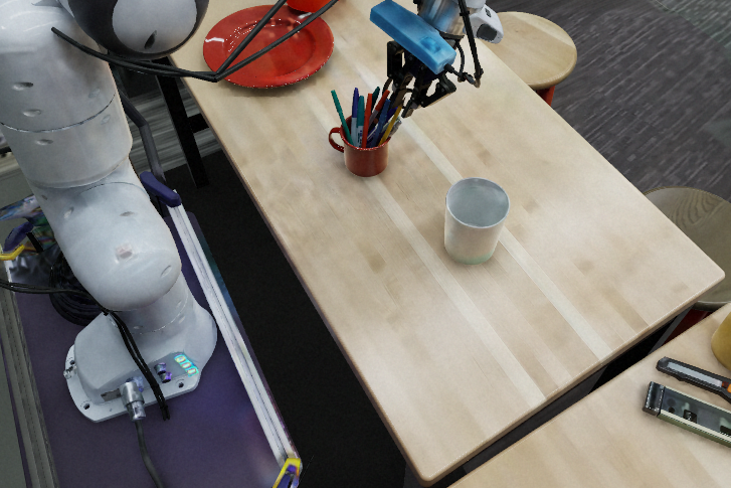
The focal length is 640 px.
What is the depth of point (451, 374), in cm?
91.7
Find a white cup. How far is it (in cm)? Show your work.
Position in the image: (476, 219)
Endpoints: (475, 264), (478, 177)
Apparent size = √((478 − 475)² + (264 − 177)²) = 87 px
Actual size ≈ 14.2 cm
Distance = focal length × actual size ÷ apparent size = 640 × 14.2 ÷ 87 = 104.5 cm
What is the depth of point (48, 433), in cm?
92.0
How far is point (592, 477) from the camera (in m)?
0.84
